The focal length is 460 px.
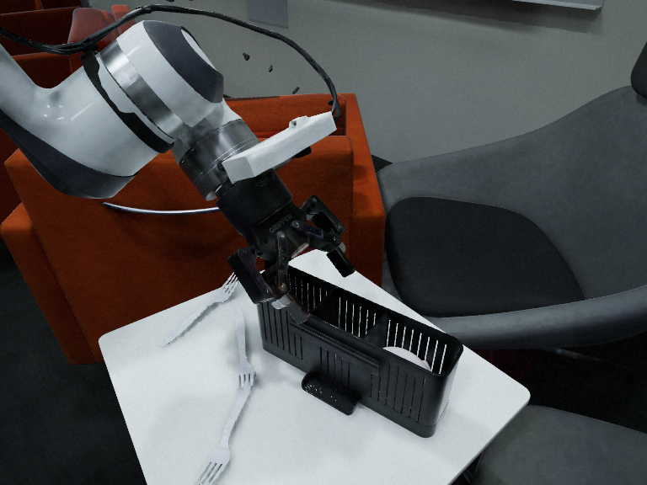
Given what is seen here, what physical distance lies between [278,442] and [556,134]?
1194 millimetres

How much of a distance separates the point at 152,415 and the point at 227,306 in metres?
0.196

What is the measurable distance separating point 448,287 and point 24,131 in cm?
89.9

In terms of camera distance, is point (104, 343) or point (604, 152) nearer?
point (104, 343)

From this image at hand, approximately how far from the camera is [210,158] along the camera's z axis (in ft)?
1.555

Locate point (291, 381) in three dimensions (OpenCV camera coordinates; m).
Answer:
(-0.041, 0.178, 0.594)

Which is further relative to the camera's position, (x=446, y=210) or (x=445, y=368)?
(x=446, y=210)

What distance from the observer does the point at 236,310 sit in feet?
2.299

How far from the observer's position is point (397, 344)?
0.556 metres

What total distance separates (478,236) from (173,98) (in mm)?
1050

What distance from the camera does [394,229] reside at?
4.201 ft

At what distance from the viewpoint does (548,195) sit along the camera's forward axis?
4.418ft

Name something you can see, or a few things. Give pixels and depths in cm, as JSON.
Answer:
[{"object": "black cutlery box", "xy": [314, 333], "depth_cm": 53.4}, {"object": "fork", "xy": [244, 364], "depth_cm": 61.3}]

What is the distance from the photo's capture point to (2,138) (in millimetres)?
1555

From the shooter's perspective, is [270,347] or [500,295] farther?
[500,295]

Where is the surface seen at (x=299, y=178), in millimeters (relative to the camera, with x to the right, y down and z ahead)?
(-49, -130, 940)

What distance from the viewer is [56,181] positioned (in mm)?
396

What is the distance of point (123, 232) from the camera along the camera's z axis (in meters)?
1.003
